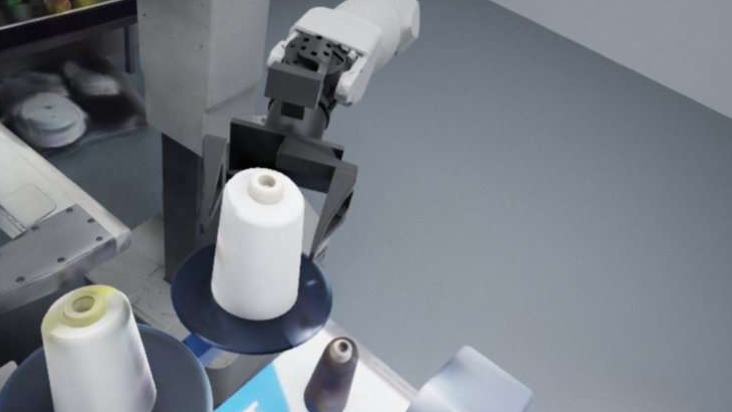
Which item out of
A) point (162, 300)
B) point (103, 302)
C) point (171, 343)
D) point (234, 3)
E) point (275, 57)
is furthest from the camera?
point (162, 300)

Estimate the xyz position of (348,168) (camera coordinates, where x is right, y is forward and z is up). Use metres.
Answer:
(-0.016, 0.507, 0.032)

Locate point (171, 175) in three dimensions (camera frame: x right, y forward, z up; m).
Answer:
(-0.435, 1.307, 0.068)

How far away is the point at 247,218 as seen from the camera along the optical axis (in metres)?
0.425

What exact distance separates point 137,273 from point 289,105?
1233 millimetres

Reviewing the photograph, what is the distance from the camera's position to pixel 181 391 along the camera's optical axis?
17.13 inches

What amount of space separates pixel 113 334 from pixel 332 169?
0.233 m

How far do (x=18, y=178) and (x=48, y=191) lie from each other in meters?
0.055

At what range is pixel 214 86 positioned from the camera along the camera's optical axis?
107.3 cm

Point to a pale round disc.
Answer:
(65, 127)

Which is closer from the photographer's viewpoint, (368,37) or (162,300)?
(368,37)

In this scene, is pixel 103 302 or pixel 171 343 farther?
pixel 171 343

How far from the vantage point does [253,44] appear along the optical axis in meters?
1.112

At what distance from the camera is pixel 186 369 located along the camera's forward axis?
44.9 cm

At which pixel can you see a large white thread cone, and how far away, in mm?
(251,237), 432 mm

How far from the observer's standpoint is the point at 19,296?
766 mm

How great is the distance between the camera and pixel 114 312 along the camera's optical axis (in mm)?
340

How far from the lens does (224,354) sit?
145.8cm

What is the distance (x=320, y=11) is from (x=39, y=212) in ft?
1.694
